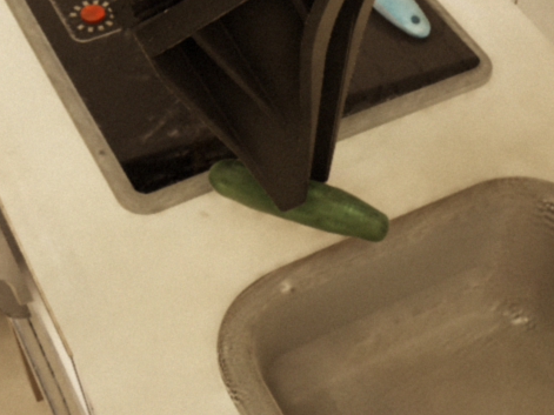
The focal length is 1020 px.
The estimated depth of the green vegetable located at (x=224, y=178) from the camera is 0.399 m.
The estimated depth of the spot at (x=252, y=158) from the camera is 0.382 m.
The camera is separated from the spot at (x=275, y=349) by 0.448 m.
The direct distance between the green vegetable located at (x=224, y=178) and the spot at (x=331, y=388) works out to 0.124 m.
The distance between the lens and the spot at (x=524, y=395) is 0.468 m.
